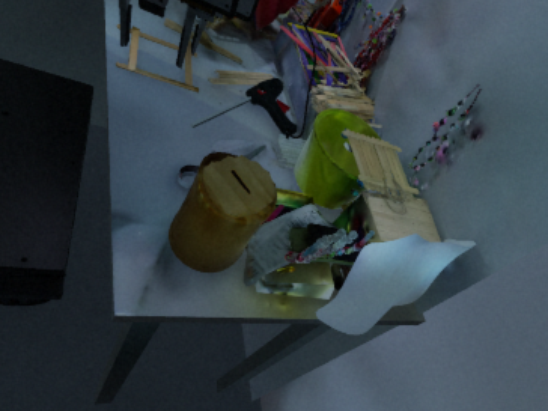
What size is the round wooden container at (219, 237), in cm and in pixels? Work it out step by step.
True size ≈ 14.3 cm
Opposite edges: (196, 270), (249, 160)
Apparent size = √((249 - 196)² + (270 - 160)²) = 122 px
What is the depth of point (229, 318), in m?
0.45
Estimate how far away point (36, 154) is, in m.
0.77
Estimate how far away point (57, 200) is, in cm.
74.2
